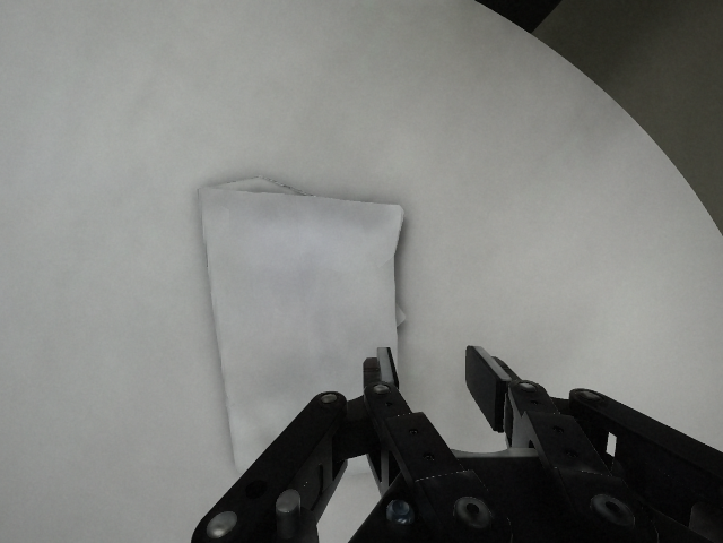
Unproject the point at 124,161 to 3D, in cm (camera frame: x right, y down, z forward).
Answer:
(-14.4, -6.7, 19.3)

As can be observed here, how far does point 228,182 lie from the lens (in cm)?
19.1

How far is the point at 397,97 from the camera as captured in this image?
193 mm

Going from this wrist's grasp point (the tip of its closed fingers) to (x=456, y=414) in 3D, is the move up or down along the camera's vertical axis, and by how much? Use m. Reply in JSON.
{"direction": "down", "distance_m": 0.054}

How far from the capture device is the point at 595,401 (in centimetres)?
10.5

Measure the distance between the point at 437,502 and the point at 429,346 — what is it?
0.162m

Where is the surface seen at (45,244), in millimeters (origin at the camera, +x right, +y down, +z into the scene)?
(-198, -17, 200)

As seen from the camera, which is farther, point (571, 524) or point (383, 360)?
point (383, 360)

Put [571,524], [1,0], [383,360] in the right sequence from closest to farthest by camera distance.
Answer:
1. [571,524]
2. [383,360]
3. [1,0]

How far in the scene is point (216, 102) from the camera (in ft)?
0.622

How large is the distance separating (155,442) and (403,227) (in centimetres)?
22.8

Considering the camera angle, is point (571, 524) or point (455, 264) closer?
point (571, 524)

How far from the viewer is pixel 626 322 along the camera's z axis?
0.220 metres

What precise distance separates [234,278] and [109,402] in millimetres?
130

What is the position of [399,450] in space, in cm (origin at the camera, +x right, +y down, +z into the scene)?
(0.9, 4.3, 7.7)

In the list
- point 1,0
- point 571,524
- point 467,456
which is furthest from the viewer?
point 1,0

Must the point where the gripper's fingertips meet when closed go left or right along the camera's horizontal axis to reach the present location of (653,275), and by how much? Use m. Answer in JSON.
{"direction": "right", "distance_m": 0.165}

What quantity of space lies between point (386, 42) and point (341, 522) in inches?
12.88

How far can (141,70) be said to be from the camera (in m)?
0.186

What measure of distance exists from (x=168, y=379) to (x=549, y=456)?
22.7 centimetres

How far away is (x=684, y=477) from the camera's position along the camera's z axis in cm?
8.0

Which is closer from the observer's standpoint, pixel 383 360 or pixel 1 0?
pixel 383 360

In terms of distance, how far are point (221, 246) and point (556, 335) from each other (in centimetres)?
22.8

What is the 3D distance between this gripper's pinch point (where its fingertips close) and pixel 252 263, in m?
0.114

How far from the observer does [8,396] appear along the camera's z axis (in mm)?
215

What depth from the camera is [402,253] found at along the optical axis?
0.682 feet

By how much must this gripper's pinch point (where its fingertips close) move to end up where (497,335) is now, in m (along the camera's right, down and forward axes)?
(0.061, -0.004, 0.058)
